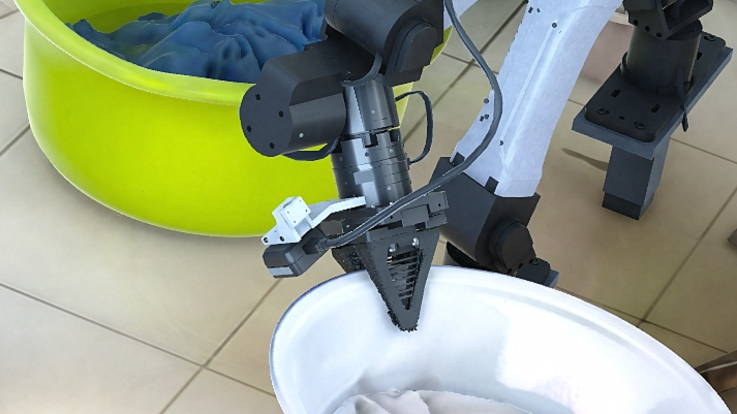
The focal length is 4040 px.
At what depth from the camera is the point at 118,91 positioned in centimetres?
357.8

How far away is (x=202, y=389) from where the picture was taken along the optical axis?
3.496m

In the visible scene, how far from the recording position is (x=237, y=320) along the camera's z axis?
358.5 centimetres

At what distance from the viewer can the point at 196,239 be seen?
3.677m

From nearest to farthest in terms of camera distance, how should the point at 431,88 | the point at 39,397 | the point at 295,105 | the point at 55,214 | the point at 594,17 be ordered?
the point at 295,105 → the point at 594,17 → the point at 39,397 → the point at 55,214 → the point at 431,88

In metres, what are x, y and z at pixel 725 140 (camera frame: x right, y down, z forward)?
(0.349, -0.065, 3.947)

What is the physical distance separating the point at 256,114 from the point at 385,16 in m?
0.122

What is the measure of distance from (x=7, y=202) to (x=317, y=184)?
0.932 ft

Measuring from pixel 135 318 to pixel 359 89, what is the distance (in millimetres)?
548

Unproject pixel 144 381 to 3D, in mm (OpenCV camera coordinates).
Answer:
(-194, 151, 3493)

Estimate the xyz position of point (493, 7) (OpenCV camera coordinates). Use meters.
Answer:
(0.126, -0.202, 4.083)

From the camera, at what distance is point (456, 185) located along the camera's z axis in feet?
10.833

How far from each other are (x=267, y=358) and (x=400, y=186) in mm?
482

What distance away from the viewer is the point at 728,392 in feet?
11.842

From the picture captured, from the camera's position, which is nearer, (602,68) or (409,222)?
(409,222)

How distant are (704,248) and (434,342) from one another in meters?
0.698

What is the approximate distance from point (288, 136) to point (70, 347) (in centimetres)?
54.9

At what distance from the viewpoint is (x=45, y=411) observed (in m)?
3.438

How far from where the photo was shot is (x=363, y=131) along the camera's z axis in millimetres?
3102

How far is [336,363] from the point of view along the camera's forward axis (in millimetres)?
3091

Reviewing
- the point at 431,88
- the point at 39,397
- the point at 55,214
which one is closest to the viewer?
the point at 39,397

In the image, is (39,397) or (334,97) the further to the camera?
(39,397)

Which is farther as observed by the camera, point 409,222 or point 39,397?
point 39,397
